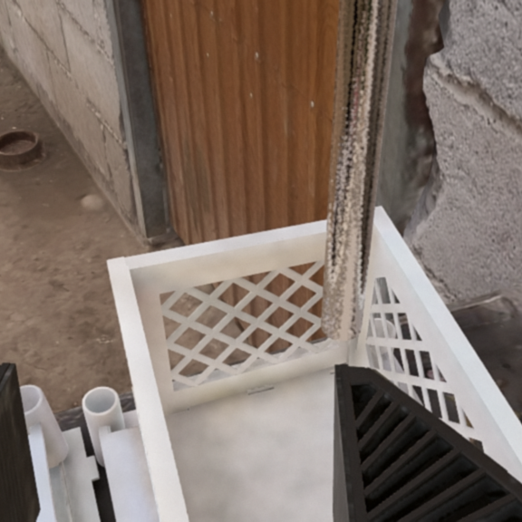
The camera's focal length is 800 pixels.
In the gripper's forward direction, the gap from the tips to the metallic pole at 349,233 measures 15 cm.
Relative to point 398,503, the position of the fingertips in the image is higher.
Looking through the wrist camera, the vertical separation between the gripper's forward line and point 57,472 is 25 cm down.
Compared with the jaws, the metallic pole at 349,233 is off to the right.
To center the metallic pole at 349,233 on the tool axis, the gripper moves 3 cm to the right and 4 cm down.
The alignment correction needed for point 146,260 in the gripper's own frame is 6 cm to the left and 11 cm down.
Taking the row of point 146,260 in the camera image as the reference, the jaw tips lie below it.
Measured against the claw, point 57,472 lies left.
